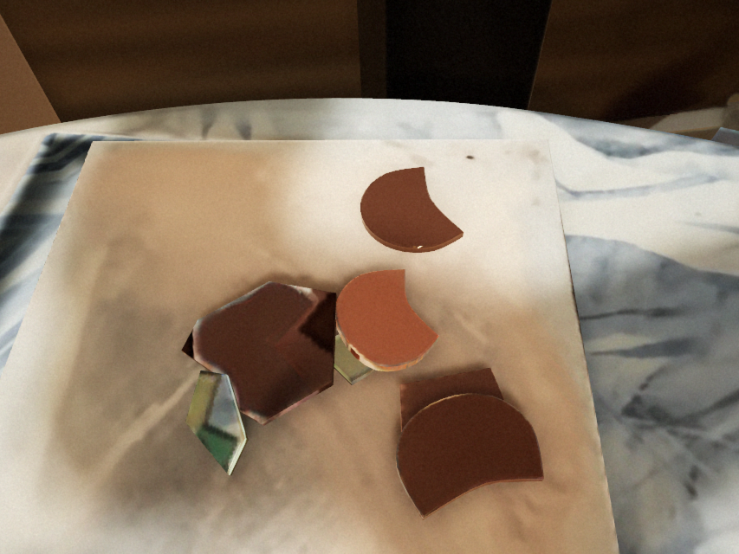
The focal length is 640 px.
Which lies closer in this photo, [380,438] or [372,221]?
[380,438]

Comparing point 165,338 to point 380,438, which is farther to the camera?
point 165,338

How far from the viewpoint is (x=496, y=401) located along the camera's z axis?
224 millimetres

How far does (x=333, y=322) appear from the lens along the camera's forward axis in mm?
243

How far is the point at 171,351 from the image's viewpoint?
0.814ft

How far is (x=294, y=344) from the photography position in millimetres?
240

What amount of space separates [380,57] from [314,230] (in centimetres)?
37.7

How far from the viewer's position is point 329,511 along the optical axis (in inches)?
8.37

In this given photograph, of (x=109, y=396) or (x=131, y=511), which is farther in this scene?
(x=109, y=396)

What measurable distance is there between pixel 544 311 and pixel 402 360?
2.44 inches

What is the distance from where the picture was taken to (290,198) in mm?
291

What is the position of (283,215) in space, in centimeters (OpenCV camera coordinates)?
(-3.8, -2.8, 28.5)

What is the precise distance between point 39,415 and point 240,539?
0.300 ft

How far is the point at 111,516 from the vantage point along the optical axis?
0.699 feet

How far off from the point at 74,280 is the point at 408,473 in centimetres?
16.3

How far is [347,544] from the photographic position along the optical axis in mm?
207

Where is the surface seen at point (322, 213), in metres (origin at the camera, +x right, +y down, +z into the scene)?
(-0.021, -0.028, 0.285)
